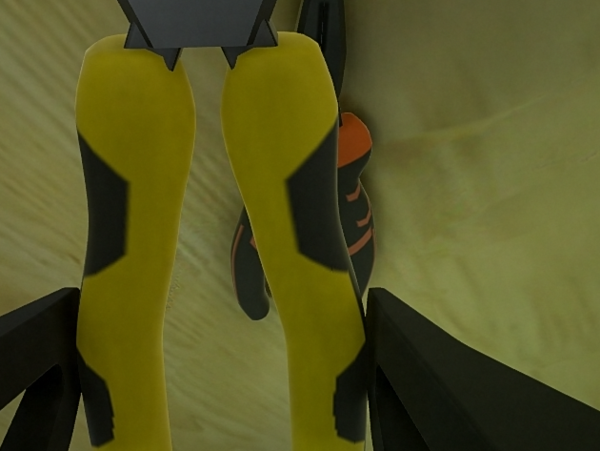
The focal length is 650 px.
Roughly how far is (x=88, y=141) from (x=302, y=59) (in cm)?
3.2

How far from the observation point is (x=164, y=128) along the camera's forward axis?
89 millimetres

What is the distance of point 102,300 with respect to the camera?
10.0cm

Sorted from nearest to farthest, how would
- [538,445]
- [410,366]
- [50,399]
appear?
[538,445] < [410,366] < [50,399]

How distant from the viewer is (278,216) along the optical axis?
0.310 ft

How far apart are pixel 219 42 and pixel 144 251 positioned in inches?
1.30

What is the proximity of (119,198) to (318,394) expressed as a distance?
48 millimetres

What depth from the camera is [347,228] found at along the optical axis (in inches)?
10.18

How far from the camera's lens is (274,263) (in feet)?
0.325

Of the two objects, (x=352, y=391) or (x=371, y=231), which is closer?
(x=352, y=391)

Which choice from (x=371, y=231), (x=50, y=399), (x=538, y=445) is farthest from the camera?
(x=371, y=231)

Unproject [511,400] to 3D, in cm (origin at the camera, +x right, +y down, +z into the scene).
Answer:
(2.1, 1.7, 6.5)

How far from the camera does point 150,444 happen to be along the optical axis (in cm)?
11.8

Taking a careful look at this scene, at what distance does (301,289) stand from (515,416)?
0.147ft

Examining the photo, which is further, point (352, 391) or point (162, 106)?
point (352, 391)

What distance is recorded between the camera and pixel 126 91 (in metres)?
0.085

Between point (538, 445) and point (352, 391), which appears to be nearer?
point (538, 445)

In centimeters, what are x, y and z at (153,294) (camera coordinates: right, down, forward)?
(-2.3, 1.1, 10.2)

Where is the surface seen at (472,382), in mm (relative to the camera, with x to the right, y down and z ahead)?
(18, 17, 69)

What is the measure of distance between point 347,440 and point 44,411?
5.3 centimetres

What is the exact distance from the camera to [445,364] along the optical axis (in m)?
0.075

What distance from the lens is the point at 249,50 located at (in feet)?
0.281

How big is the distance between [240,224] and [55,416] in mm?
160
